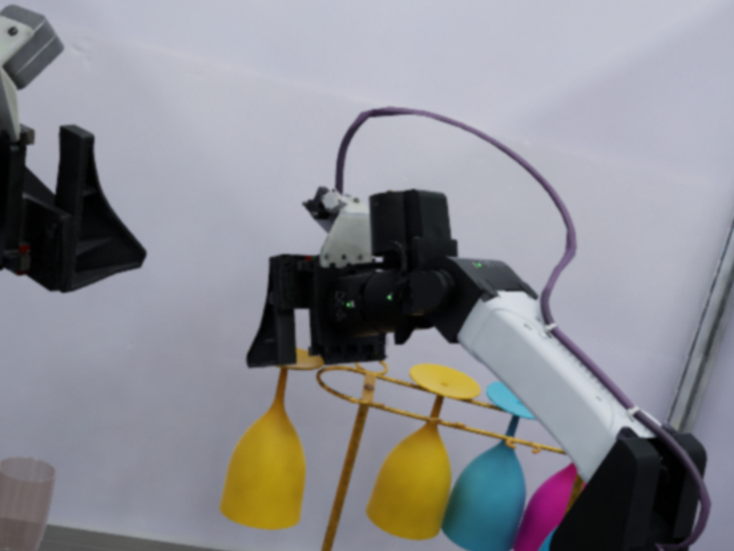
What's the depth of the spot at (x=257, y=425) in this frame? Roughly is fine. Use a full sentence.
Answer: The scene depth at the spot at (x=257, y=425) is 4 feet.
camera to the clear wine glass near (x=29, y=481) distance pls
Roughly is fine. Use a full sentence.
Answer: The distance between the camera and the clear wine glass near (x=29, y=481) comes out to 4 feet.
which is nearer, the spot at (x=411, y=205) or the blue wine glass near (x=475, y=506)
Use a full sentence.
Answer: Between the spot at (x=411, y=205) and the blue wine glass near (x=475, y=506), the one closer to the camera is the spot at (x=411, y=205).
Quick one: depth of the yellow wine glass near (x=279, y=462)? Roughly is fine. Use a full sentence.
Answer: In this image, the depth of the yellow wine glass near (x=279, y=462) is roughly 4 feet.
i need the depth for the spot at (x=89, y=268)
Roughly is fine. Use a full sentence.
Answer: The image puts the spot at (x=89, y=268) at a depth of 3 feet.
whether the spot at (x=475, y=262) is farther from the viewer than the spot at (x=53, y=293)
Answer: Nope.
